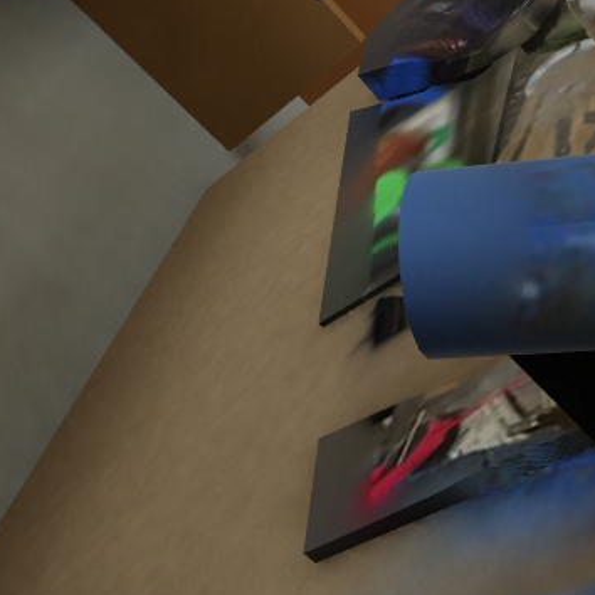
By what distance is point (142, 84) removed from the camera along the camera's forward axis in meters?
0.842

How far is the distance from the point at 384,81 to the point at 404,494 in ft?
1.153

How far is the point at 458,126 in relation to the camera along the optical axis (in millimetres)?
414

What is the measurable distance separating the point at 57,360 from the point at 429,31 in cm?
36.0

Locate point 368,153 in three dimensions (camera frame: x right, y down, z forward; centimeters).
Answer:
(4.3, -8.7, 49.6)

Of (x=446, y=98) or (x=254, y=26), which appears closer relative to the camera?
(x=446, y=98)

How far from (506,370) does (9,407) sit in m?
0.437

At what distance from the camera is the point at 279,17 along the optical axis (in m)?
0.779

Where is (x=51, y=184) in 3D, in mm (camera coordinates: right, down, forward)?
(-205, -95, 703)

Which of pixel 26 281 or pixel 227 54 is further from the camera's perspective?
pixel 227 54

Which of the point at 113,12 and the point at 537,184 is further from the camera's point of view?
the point at 113,12

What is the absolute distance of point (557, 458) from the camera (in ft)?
0.680

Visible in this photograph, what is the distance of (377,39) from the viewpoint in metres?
0.580

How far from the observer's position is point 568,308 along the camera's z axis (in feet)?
0.373

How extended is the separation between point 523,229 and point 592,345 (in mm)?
21

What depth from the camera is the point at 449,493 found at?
8.86 inches

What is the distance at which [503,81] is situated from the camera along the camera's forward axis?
16.00 inches
